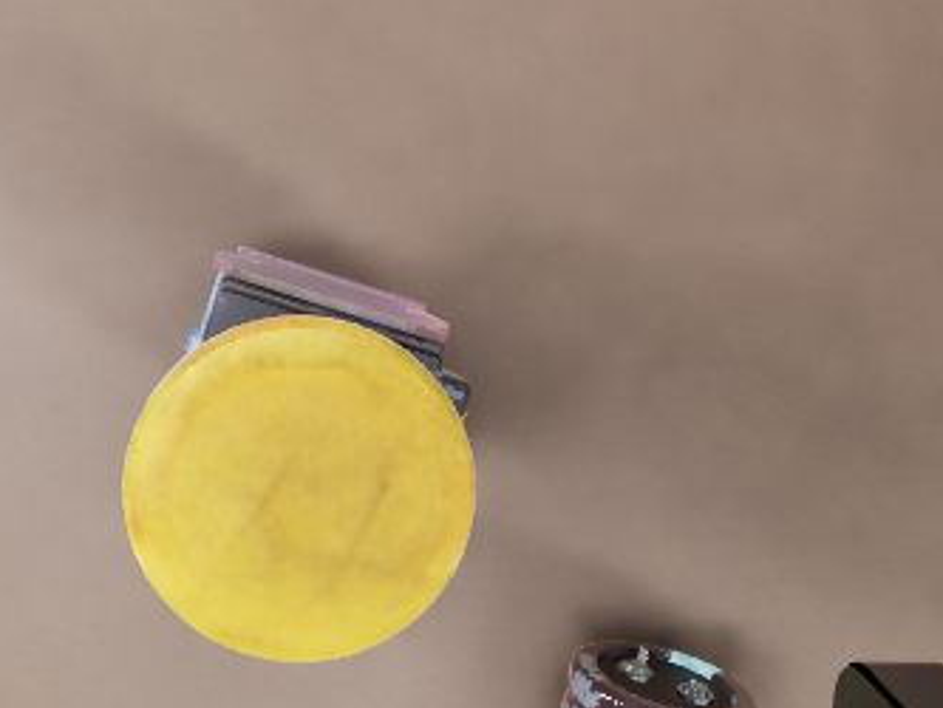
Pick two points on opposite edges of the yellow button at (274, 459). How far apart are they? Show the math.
True size ~ 3.8 cm
Edges: (138, 416), (472, 522)
Size in the image = sqrt((472 - 138)**2 + (522 - 416)**2) = 350 px
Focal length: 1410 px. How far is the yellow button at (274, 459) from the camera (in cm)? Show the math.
Depth = focal length * true size / size in the image = 1410 * 3.8 / 350 = 15.3 cm
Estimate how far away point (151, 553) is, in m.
0.15
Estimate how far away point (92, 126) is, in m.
0.22
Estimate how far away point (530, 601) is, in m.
0.23
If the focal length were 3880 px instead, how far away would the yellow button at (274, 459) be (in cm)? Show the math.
Depth = focal length * true size / size in the image = 3880 * 3.8 / 350 = 42.1 cm
